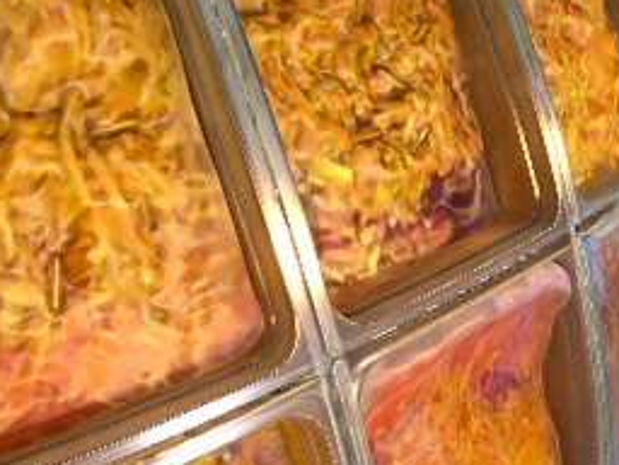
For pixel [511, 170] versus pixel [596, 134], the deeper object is pixel [596, 134].
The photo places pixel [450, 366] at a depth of 56.5 centimetres.
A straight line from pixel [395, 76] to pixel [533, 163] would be 16.9 centimetres long.
